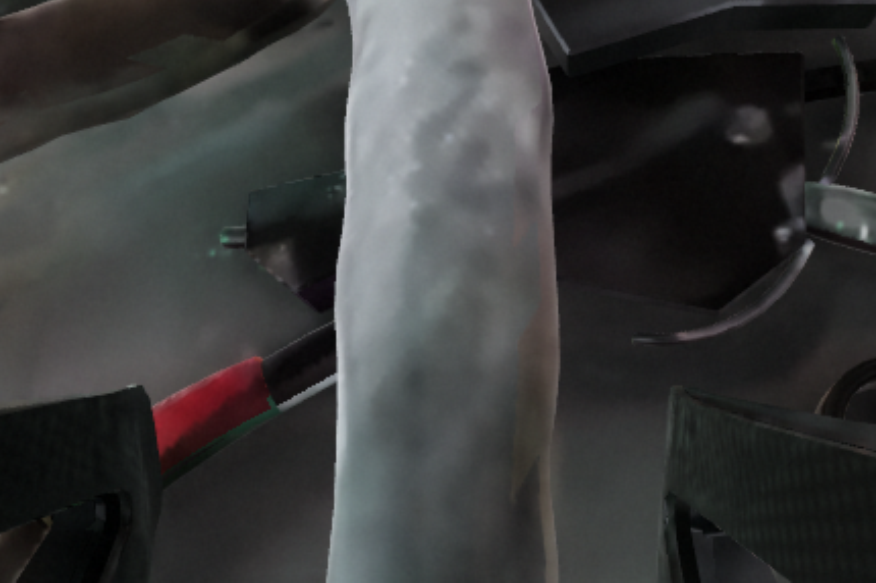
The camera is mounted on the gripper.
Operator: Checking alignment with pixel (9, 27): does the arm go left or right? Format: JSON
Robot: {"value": "left"}
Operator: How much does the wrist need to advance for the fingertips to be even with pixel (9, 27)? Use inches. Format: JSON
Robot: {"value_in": 4.1}
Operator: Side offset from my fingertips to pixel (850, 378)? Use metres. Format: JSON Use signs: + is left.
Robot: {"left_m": -0.081}
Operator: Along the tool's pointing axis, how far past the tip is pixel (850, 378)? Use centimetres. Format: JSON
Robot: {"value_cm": 7.5}
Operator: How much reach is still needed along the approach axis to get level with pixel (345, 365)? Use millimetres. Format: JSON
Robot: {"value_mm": 21}
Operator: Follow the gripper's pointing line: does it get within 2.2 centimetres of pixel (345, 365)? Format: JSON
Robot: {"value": true}
